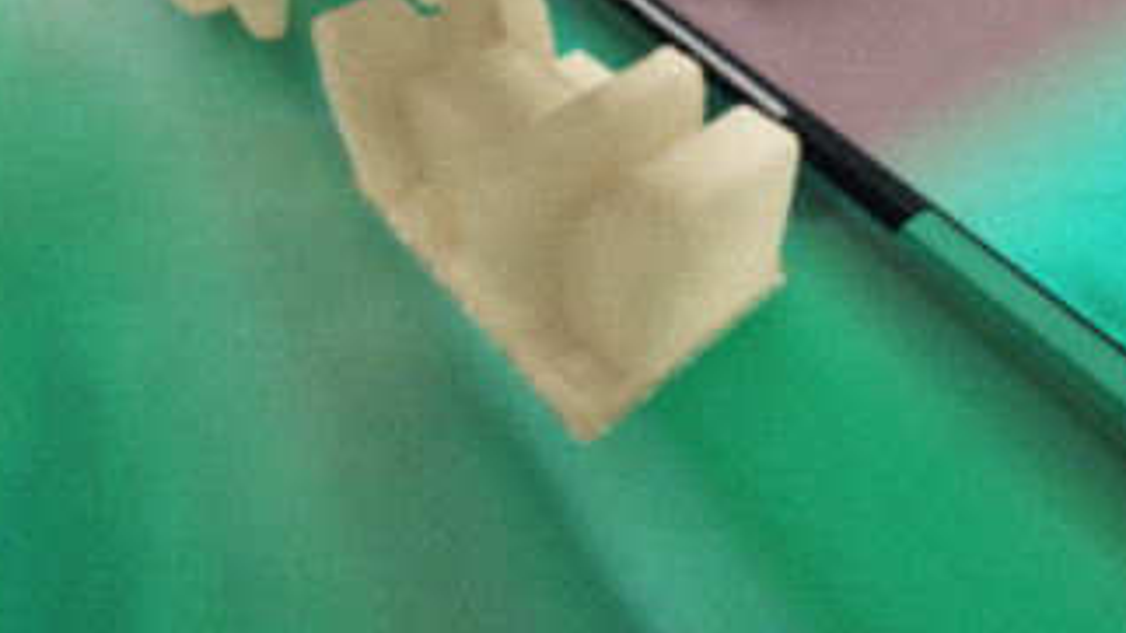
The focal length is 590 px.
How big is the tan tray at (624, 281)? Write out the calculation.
Real size ≈ 21.6 cm
Edges: (441, 11), (723, 333)
Size in the image = √((723 - 441)² + (333 - 11)²) = 428 px
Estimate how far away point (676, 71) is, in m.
0.237
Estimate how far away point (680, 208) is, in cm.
21.2
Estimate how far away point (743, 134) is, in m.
0.232
